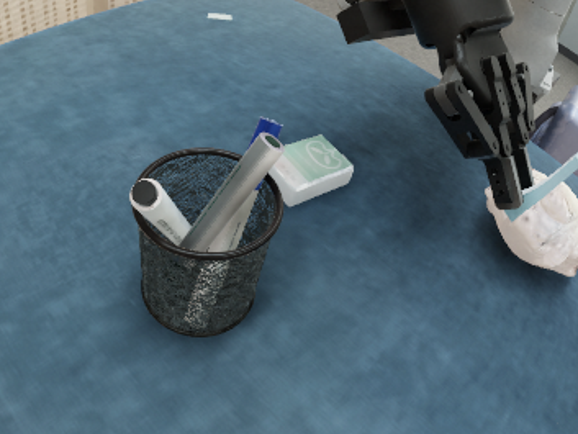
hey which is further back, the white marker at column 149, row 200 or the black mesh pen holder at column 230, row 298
the black mesh pen holder
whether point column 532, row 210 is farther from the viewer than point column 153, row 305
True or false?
true
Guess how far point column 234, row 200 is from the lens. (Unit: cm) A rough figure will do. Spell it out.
twenty-five centimetres
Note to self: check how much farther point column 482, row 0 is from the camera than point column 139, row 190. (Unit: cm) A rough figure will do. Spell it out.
five centimetres
